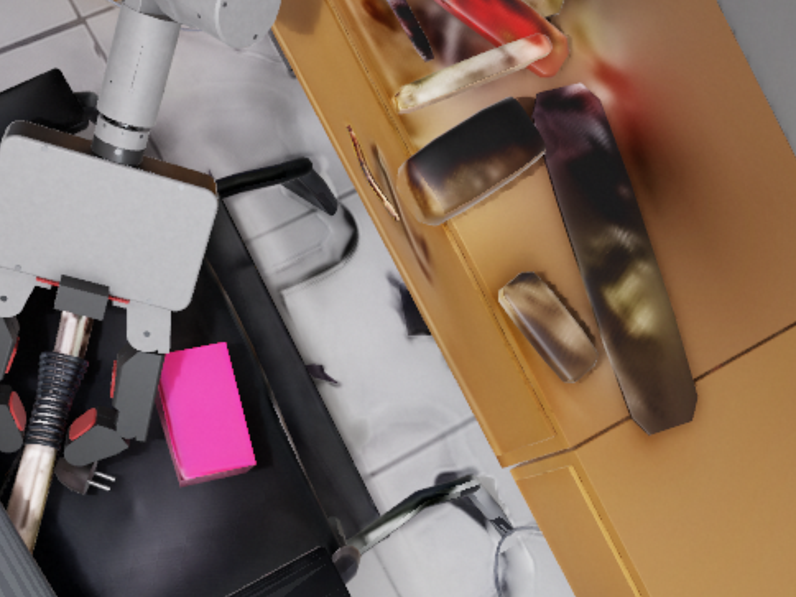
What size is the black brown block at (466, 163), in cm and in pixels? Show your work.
True size ≈ 12.5 cm
Edges: (406, 203), (531, 120)
Size in pixels = √((531 - 406)² + (203 - 120)²) = 150 px
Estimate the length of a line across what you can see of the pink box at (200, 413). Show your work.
True size ≈ 12.5 cm
Edges: (185, 350), (217, 478)
Size in pixels = √((217 - 185)² + (478 - 350)²) = 132 px
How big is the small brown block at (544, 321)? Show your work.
True size ≈ 10.0 cm
Edges: (511, 280), (585, 373)
Size in pixels = √((585 - 511)² + (373 - 280)²) = 119 px
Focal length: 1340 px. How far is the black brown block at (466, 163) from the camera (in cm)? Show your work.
Depth = focal length × true size / size in pixels = 1340 × 12.5 / 150 = 111.7 cm
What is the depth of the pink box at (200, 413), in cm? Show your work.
Depth = focal length × true size / size in pixels = 1340 × 12.5 / 132 = 126.9 cm
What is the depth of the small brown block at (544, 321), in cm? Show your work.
Depth = focal length × true size / size in pixels = 1340 × 10.0 / 119 = 112.6 cm
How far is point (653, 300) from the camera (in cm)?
117.4
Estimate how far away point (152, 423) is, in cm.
132.9
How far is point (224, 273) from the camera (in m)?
1.78
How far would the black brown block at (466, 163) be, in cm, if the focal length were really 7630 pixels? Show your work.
Depth = focal length × true size / size in pixels = 7630 × 12.5 / 150 = 635.8 cm
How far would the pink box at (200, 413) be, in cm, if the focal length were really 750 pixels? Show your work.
Depth = focal length × true size / size in pixels = 750 × 12.5 / 132 = 71.0 cm
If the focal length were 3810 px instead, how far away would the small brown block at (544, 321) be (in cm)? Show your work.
Depth = focal length × true size / size in pixels = 3810 × 10.0 / 119 = 320.2 cm
